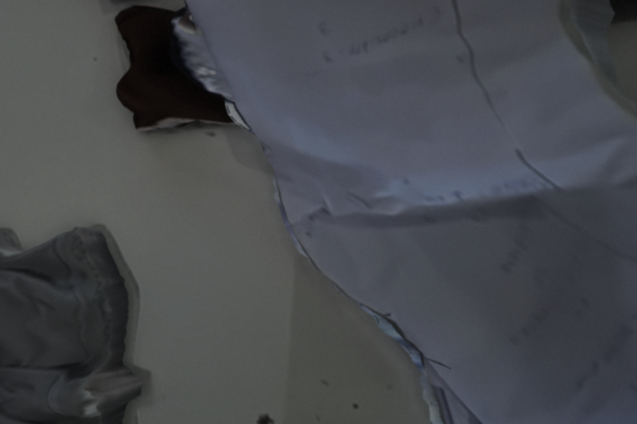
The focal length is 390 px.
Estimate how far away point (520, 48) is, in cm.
16.9
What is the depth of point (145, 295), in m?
0.268
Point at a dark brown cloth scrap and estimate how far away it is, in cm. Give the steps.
Location: (155, 85)
Endpoints: (168, 8), (178, 126)
Size in pixels = √((178 − 168)² + (126 − 8)²) = 118 px
True size ≈ 7.3 cm
Distance from the camera = focal length × true size / size in pixels = 390 × 7.3 / 118 = 24.1 cm
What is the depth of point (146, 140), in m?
0.263
